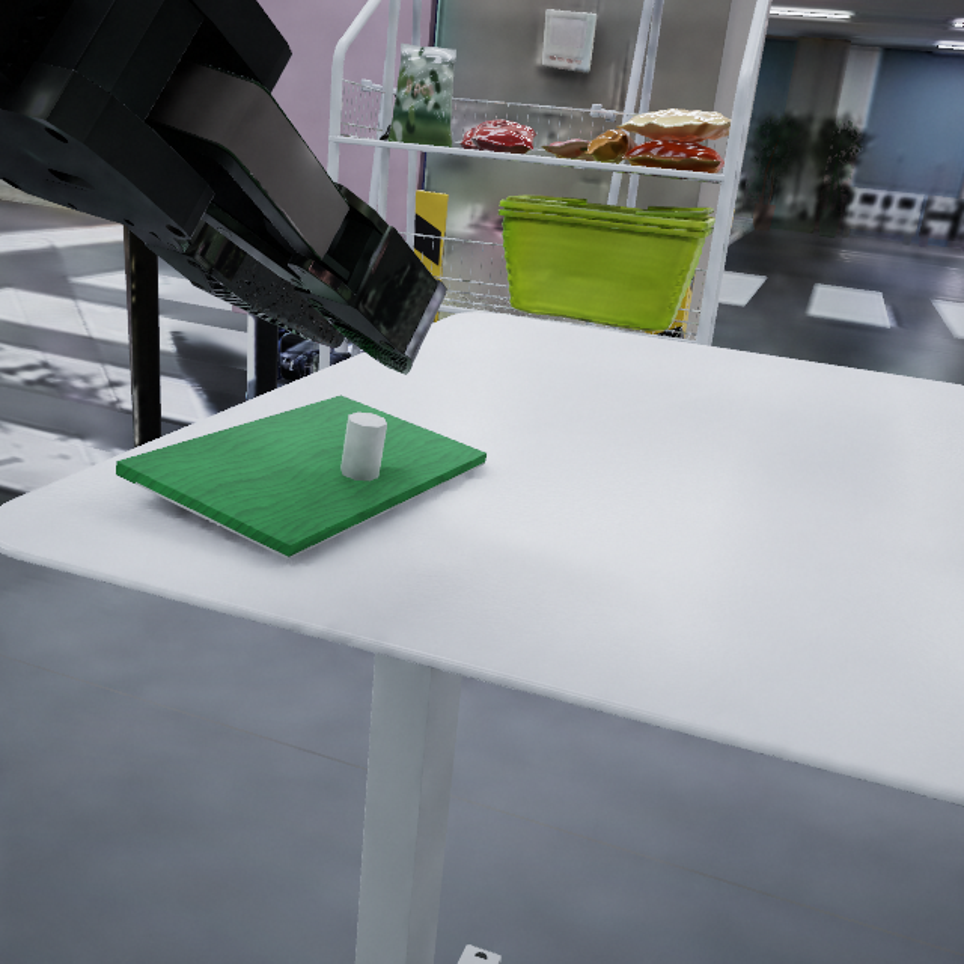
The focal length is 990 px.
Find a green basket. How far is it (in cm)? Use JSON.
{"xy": [589, 274], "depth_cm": 172.0}
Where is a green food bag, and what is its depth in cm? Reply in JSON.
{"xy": [424, 97], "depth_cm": 171.4}
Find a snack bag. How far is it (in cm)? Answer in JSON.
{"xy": [518, 136], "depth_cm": 169.0}
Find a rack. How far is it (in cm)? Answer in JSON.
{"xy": [657, 20], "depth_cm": 204.2}
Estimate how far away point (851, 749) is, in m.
0.288
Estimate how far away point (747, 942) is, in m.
1.270
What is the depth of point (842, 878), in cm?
140.1
